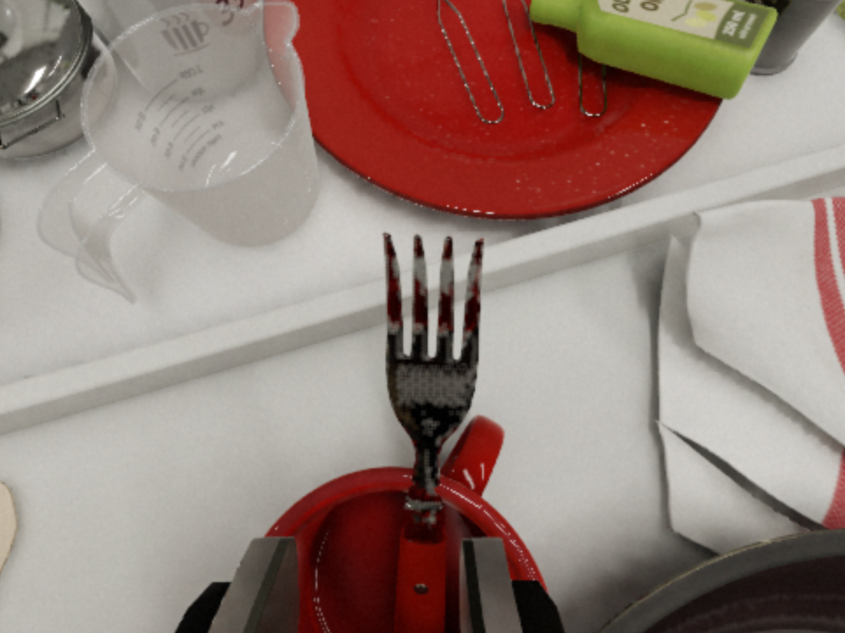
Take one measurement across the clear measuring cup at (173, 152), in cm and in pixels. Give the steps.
True size ≈ 8.6 cm
Opposite edges: (72, 165), (311, 135)
Apparent size = √((311 - 72)² + (165 - 135)²) = 241 px
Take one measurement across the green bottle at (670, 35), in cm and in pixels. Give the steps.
True size ≈ 11.6 cm
Opposite edges: (531, 4), (759, 55)
Apparent size = √((759 - 531)² + (55 - 4)²) = 234 px
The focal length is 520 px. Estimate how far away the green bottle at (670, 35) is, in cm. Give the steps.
Distance = focal length · true size / apparent size = 520 · 11.6 / 234 = 25.8 cm
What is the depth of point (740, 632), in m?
0.208
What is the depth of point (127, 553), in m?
0.220
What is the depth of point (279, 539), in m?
0.088
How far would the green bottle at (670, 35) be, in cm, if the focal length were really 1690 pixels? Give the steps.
Distance = focal length · true size / apparent size = 1690 · 11.6 / 234 = 83.8 cm
